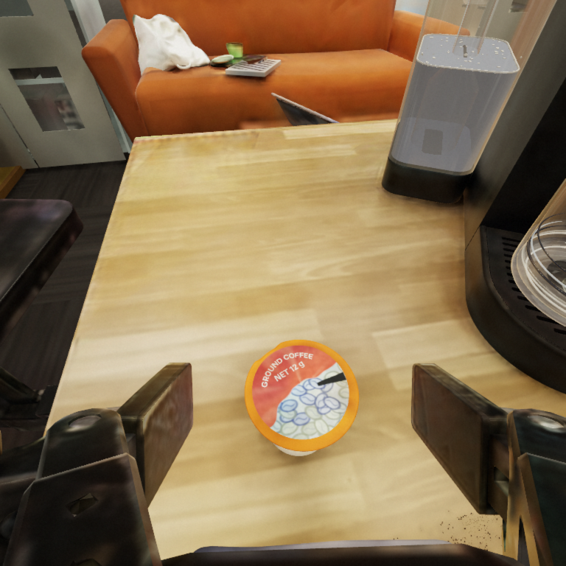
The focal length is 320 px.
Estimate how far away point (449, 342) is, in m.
0.208
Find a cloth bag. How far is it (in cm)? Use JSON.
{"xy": [181, 54], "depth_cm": 160.0}
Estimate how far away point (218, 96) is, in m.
1.497
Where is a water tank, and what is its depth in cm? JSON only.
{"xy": [454, 52], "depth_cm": 22.8}
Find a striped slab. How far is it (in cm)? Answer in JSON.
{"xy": [267, 68], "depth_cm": 151.5}
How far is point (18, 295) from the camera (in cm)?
23.2
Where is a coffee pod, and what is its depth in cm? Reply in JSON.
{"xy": [295, 376], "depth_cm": 14.5}
